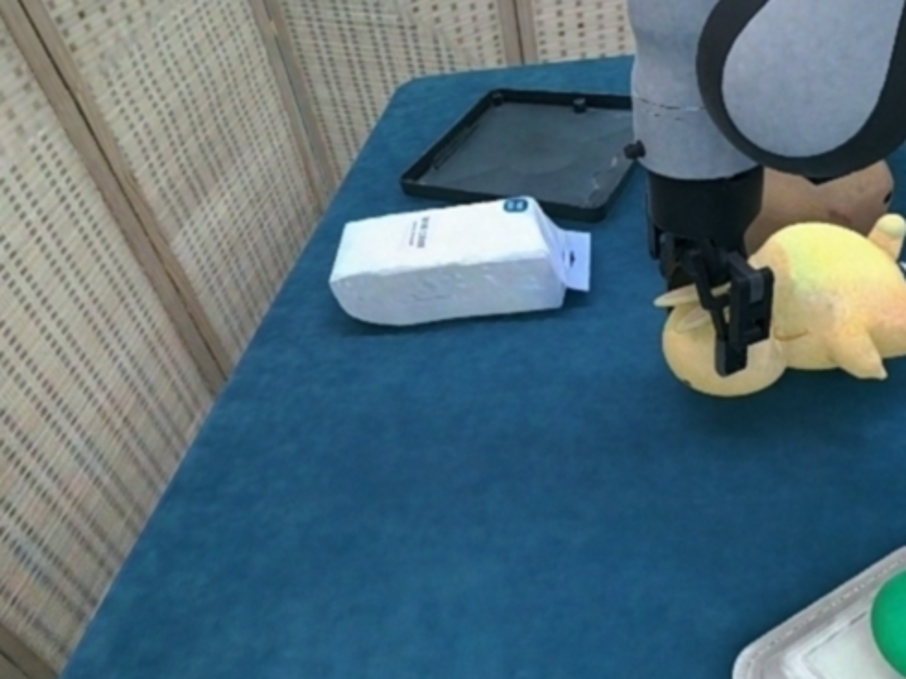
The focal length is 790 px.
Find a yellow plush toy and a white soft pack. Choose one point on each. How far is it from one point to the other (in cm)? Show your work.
Yellow plush toy: at (871, 303), depth: about 57.8 cm
White soft pack: at (473, 262), depth: about 76.2 cm
Difference across the image: about 29.8 cm
Depth difference = 76.2 - 57.8 = 18.4 cm
Distance = sqrt(difference across the image^2 + depth difference^2) = sqrt(29.8^2 + 18.4^2) = 35.0 cm
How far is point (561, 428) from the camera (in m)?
0.67
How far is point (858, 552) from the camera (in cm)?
54.0
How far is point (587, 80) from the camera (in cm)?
119.2
